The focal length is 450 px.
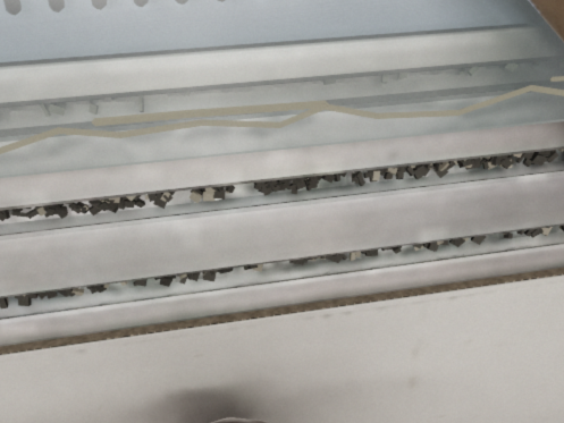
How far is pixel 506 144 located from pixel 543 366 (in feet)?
0.35

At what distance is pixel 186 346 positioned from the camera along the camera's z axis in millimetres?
158

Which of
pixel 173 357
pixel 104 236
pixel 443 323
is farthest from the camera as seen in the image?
pixel 443 323

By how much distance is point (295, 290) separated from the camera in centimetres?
16.0

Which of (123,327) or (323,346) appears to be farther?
(323,346)

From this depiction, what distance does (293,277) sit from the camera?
0.543 feet

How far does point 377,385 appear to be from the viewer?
184 millimetres

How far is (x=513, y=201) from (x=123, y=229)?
0.447ft

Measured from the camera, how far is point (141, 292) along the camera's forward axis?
0.15 m

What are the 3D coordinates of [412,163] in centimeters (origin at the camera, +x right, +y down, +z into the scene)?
(4.3, -1.5, 15.3)

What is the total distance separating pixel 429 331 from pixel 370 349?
2.5 centimetres

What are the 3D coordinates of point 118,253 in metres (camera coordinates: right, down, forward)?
(-0.053, 0.014, 0.140)

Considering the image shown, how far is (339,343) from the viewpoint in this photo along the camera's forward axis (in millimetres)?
172

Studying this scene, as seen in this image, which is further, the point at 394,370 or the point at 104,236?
the point at 394,370

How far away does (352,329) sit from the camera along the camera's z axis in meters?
0.17

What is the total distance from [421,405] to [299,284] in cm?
8.7

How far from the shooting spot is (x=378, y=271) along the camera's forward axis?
0.17 metres

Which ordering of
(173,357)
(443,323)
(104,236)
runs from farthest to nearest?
(443,323)
(173,357)
(104,236)

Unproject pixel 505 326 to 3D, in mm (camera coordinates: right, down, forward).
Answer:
(90, 47, 188)

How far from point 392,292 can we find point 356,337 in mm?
22

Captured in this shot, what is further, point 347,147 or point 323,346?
point 323,346

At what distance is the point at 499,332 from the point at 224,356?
114 mm

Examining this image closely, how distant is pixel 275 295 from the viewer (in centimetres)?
15.9
